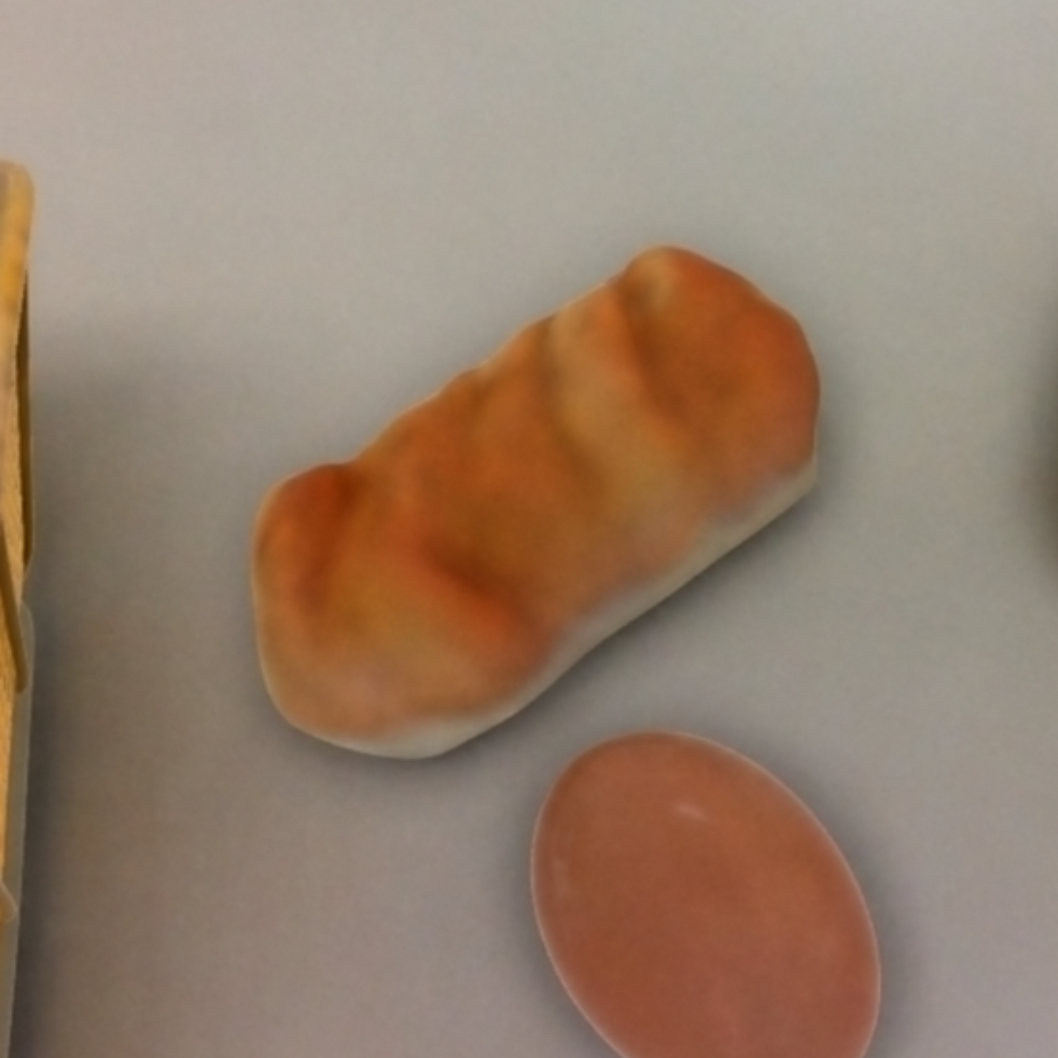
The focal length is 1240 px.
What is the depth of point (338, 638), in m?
0.203
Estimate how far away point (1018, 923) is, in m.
0.201
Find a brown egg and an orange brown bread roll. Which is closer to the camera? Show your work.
Brown egg: at (736, 896), depth ≈ 16.7 cm
Orange brown bread roll: at (651, 389), depth ≈ 22.0 cm
Comparison: 16.7 < 22.0
Closer: brown egg
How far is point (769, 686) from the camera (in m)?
0.226
